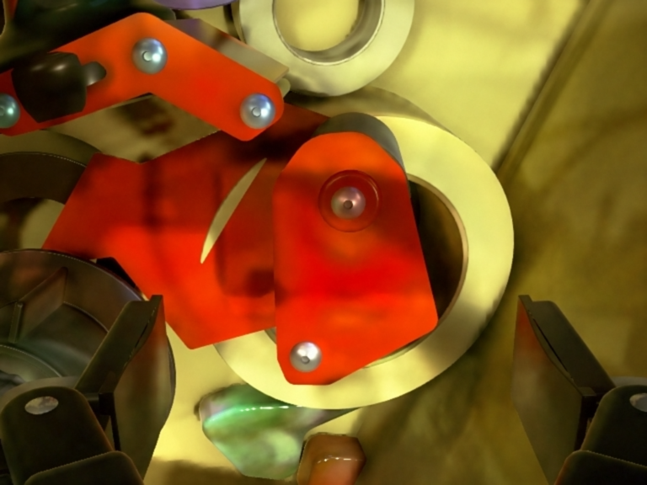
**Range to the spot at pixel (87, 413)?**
Roughly 100mm from the viewpoint.

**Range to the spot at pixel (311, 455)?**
Roughly 348mm from the viewpoint.

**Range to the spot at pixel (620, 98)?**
Roughly 268mm from the viewpoint.

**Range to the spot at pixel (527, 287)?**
Roughly 284mm from the viewpoint.

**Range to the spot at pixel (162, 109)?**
Roughly 276mm from the viewpoint.

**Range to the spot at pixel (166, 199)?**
Roughly 251mm from the viewpoint.

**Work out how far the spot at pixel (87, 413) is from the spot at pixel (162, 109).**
Looks like 191mm.

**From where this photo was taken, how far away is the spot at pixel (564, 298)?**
Estimated at 265mm.

